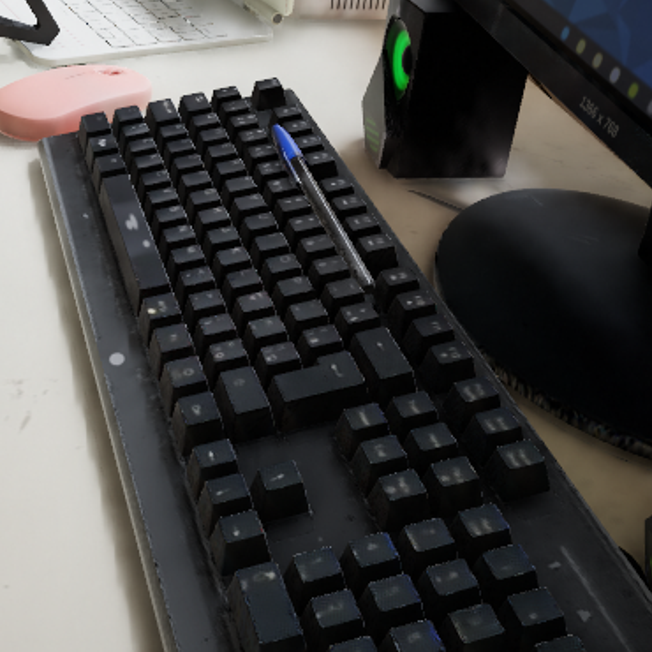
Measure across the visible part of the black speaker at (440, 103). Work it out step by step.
True span ~ 10.2 cm
Endpoints: (423, 179), (463, 8)
Span in the image = sqrt((463 - 423)**2 + (179 - 8)**2) = 176 px
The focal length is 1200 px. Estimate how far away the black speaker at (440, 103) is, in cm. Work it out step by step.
Depth = focal length * true span / span in the image = 1200 * 10.2 / 176 = 69.5 cm
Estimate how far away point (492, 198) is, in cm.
67.3
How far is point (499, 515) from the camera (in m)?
0.396
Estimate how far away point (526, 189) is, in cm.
68.8
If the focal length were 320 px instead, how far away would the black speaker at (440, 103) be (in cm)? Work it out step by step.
Depth = focal length * true span / span in the image = 320 * 10.2 / 176 = 18.5 cm
